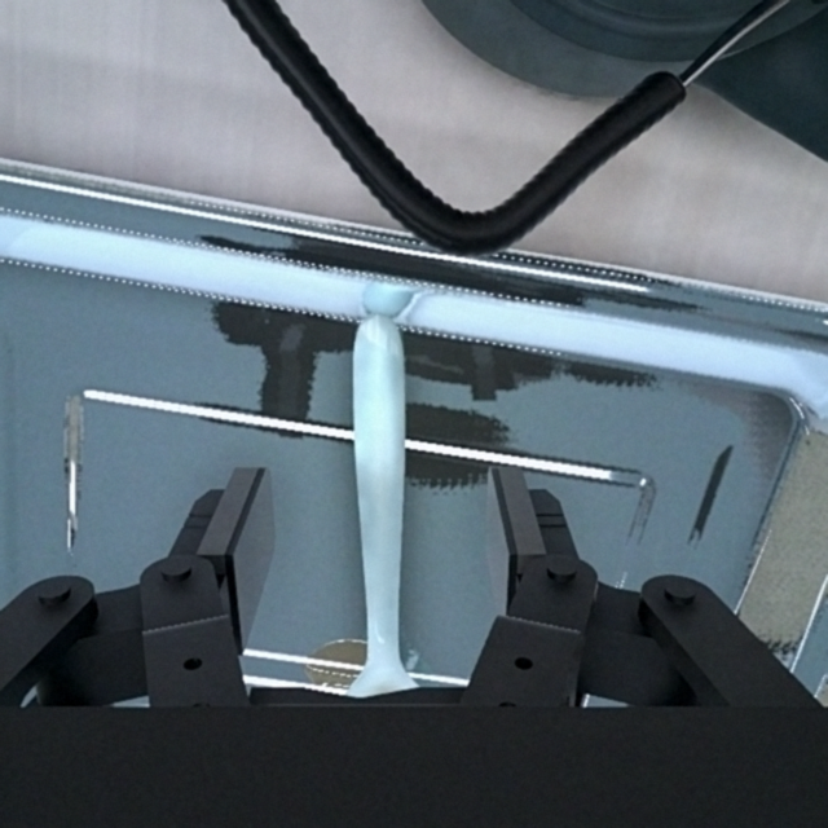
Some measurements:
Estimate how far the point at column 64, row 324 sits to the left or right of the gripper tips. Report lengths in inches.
left by 2.9 in
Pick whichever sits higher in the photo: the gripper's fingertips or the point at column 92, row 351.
the point at column 92, row 351
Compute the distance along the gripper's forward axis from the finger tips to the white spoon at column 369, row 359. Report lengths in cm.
approx. 2.7 cm
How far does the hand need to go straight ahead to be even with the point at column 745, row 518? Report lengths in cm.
approx. 3.4 cm
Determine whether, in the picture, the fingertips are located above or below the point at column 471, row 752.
above
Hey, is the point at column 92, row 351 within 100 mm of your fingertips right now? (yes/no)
yes
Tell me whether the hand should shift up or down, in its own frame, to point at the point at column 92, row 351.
up
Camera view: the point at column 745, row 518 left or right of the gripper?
right
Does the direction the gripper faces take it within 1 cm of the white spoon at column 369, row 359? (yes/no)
no
